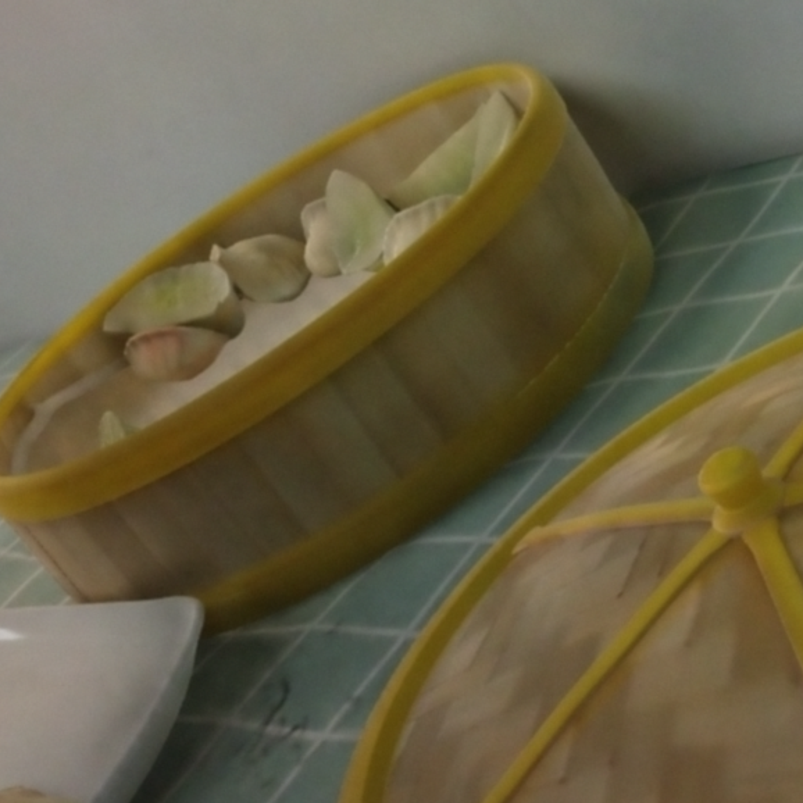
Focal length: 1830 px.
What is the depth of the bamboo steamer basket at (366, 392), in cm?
62.8
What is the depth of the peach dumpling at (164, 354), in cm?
79.8
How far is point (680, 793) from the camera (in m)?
0.35
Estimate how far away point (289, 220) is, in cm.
80.6
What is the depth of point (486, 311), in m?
0.59
